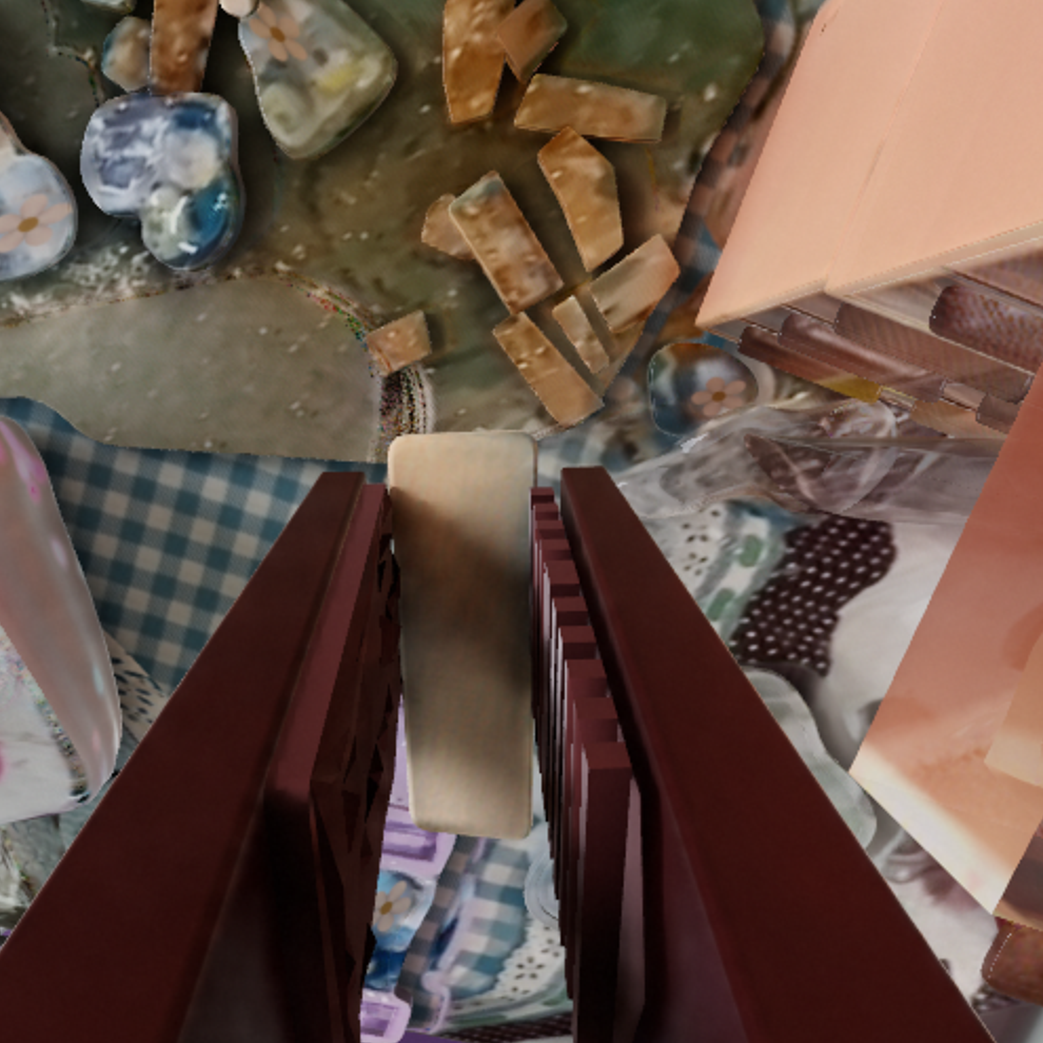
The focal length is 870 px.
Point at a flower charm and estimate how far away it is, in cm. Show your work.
Pixel: (675, 386)
Edges: (649, 403), (741, 360)
Apparent size = sqrt((741 - 649)**2 + (403 - 360)**2) = 102 px
Physical size ~ 3.4 cm
Distance = focal length * physical size / apparent size = 870 * 3.4 / 102 = 29.0 cm
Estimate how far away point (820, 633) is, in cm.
31.9
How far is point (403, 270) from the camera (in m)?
0.284
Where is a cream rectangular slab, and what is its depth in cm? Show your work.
Pixel: (451, 641)
Edges: (463, 432), (463, 833)
Apparent size = 833 - 432 = 401 px
Physical size ~ 3.8 cm
Distance = focal length * physical size / apparent size = 870 * 3.8 / 401 = 8.2 cm
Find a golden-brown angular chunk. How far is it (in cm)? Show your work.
Pixel: (588, 220)
Edges: (560, 131), (615, 252)
Apparent size = sqrt((615 - 560)**2 + (252 - 131)**2) = 133 px
Physical size ~ 4.0 cm
Distance = focal length * physical size / apparent size = 870 * 4.0 / 133 = 26.2 cm
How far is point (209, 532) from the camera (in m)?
0.308
